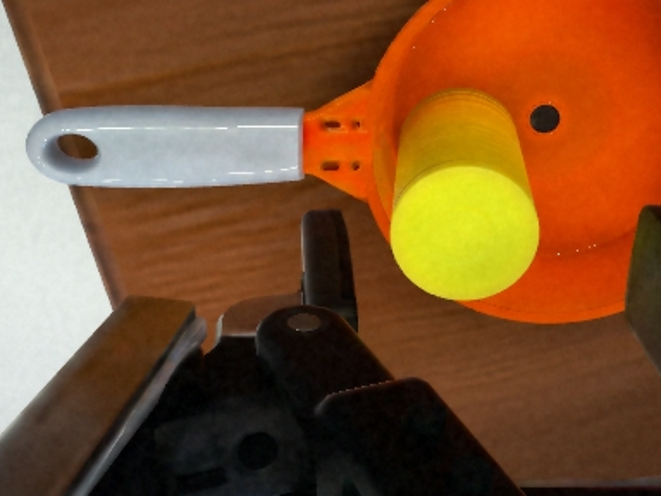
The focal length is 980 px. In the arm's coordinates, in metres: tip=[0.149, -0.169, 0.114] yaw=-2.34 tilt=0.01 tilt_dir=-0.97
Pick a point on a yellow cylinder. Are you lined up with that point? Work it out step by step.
Yellow cylinder: at (453, 219)
Spot straight below the gripper: (459, 198)
Offset right in the image ≈ -0.001 m
Offset up in the image ≈ -0.004 m
Image right, in the arm's axes = (cos(yaw), sin(yaw)) = (cos(-2.34), sin(-2.34)) = (-0.696, -0.718)
Image up, in the arm's axes = (-sin(yaw), cos(yaw)) = (0.718, -0.696)
Move = offset right * image right + offset up * image up = -0.001 * (-0.696, -0.718) + (-0.004) * (0.718, -0.696) = (-0.002, 0.004) m
New position = tip + move = (0.149, -0.169) + (-0.002, 0.004) = (0.147, -0.165) m
Distance to move = sqrt((-0.002)^2 + 0.004^2) = 0.004 m
Lined up (within 0.02 m)? 0.004 < 0.02, so yes
